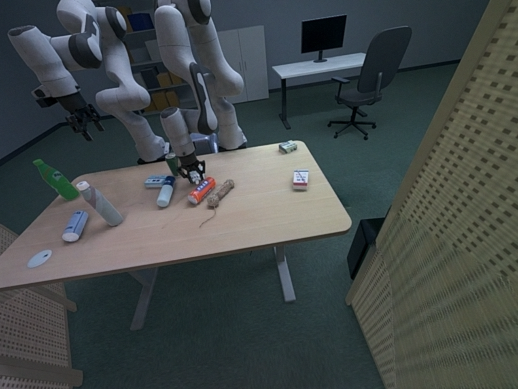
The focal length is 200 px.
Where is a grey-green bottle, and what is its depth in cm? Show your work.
Location: (94, 197)
Opposite edges: (85, 189), (119, 222)
Size in the image = sqrt((119 - 85)**2 + (222 - 189)**2) = 47 px
Actual size ~ 18.6 cm
Distance = focal length * actual size / size in the image = 200 * 18.6 / 47 = 79.1 cm
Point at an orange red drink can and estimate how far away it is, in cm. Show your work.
Location: (206, 187)
Opposite edges: (190, 201), (213, 178)
Size in the image = sqrt((213 - 190)**2 + (201 - 178)**2) = 33 px
Actual size ~ 14.9 cm
Distance = focal length * actual size / size in the image = 200 * 14.9 / 33 = 90.3 cm
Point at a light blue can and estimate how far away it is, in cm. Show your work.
Location: (79, 216)
Opposite edges: (68, 241), (83, 211)
Size in the image = sqrt((83 - 68)**2 + (241 - 211)**2) = 34 px
Actual size ~ 13.5 cm
Distance = focal length * actual size / size in the image = 200 * 13.5 / 34 = 79.4 cm
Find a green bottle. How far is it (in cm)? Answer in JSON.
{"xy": [66, 191], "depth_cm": 97.3}
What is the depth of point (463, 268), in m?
0.435
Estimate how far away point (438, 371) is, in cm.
54.0
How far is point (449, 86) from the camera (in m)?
0.407
